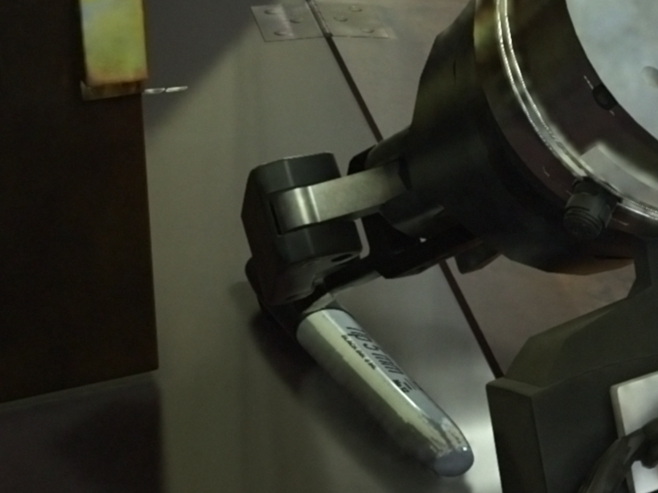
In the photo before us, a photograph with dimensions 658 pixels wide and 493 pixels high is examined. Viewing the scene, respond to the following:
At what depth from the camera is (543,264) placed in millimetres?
578

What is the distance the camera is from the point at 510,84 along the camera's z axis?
0.520 meters

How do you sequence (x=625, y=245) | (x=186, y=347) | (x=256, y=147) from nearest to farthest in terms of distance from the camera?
(x=625, y=245)
(x=186, y=347)
(x=256, y=147)

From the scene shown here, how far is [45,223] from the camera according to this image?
0.713 meters

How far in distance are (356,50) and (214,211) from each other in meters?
0.166

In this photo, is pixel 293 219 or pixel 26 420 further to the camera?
pixel 26 420

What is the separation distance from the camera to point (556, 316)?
792mm

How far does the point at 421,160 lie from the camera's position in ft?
1.917

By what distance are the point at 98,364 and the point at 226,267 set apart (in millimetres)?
93

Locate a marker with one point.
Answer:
(416, 429)

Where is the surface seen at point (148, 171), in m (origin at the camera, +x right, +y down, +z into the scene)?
(-0.068, -0.028, 0.893)

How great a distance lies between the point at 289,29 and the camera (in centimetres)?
102.1

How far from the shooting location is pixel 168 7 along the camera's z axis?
1.049 metres

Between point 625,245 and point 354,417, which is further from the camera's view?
point 354,417

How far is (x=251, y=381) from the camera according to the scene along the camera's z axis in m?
0.749

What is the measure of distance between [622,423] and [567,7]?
92mm

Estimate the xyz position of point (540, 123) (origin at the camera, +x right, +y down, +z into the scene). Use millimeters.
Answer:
(46, -27, 516)

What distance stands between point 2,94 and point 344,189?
137mm
